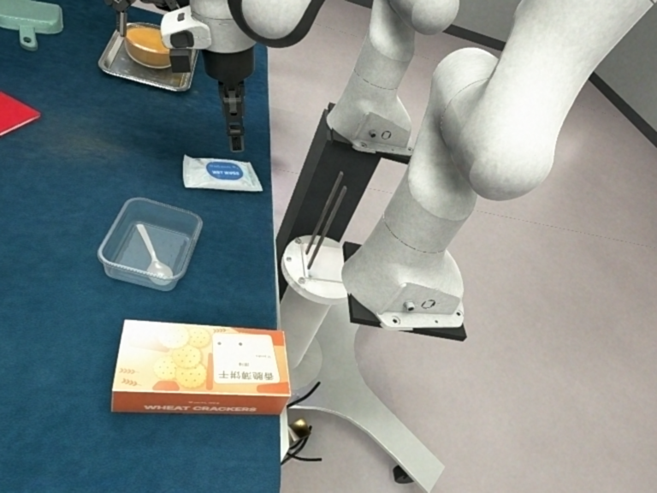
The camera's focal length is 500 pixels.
1. How far away does the white spoon at x=166, y=271 sit from the point where this was shot? Measure in meters.
The white spoon at x=166, y=271 has a depth from the camera of 0.716m.
2. Quick one: depth of the food box at x=247, y=383? Measure in meters.
Seen from the camera, the food box at x=247, y=383 lies at a depth of 0.588m.
3. Which is nearest the camera out of the clear plastic container at x=180, y=228 and the point at x=383, y=59?
Comparing the clear plastic container at x=180, y=228 with the point at x=383, y=59, the nearer to the camera is the clear plastic container at x=180, y=228.
4. I need to know which of the point at x=331, y=156 and the point at x=505, y=144 is farther from the camera.
From the camera's viewpoint, the farther of the point at x=331, y=156 and the point at x=505, y=144 is the point at x=331, y=156.
5. Is the separation between the point at x=327, y=159 and the camera under 2m?
yes
6. How far does the camera sit from the point at x=192, y=17? Measure in meters.
The distance from the camera to the point at x=192, y=17 is 0.662m.
